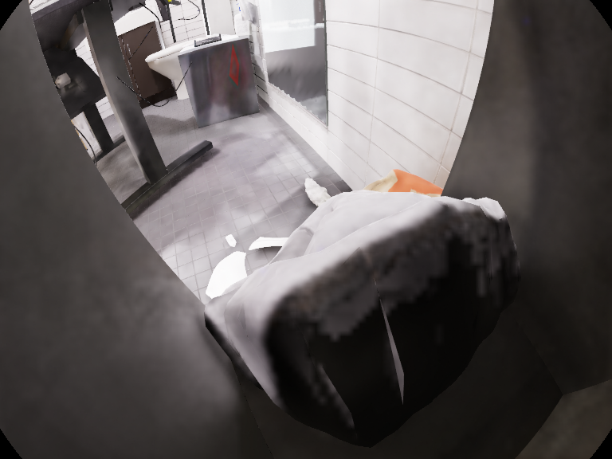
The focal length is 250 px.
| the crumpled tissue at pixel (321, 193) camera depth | 790 mm |
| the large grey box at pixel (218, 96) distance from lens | 1145 mm |
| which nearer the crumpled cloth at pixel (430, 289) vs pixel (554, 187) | The crumpled cloth at pixel (430, 289) |
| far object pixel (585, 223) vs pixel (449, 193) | Pixel (449, 193) |
